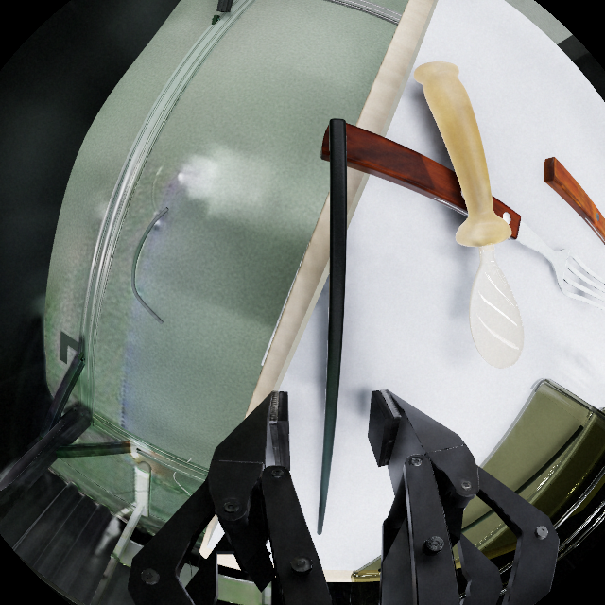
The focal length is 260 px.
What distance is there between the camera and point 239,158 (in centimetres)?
65.3

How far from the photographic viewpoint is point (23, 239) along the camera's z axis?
0.496 metres

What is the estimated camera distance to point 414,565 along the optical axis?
0.027 m

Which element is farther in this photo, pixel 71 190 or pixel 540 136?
pixel 71 190

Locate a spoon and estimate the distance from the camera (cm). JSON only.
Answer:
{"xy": [492, 325], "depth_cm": 8.9}

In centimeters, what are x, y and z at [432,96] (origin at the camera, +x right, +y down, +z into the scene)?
(5.1, -8.1, 7.2)

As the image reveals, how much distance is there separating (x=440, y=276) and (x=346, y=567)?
27.0 centimetres

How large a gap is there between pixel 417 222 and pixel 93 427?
1.350m

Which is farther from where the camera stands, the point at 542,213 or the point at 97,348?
the point at 97,348

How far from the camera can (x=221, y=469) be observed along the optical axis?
0.174 ft

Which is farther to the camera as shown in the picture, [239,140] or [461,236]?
[239,140]

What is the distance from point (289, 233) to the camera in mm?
700

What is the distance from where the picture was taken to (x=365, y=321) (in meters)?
0.106

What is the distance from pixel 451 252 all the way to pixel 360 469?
121mm

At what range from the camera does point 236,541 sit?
0.038 metres

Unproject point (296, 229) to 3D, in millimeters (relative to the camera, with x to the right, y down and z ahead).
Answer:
(-17, -200, 698)

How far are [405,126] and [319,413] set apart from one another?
0.134 meters

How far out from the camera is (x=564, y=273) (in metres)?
0.100
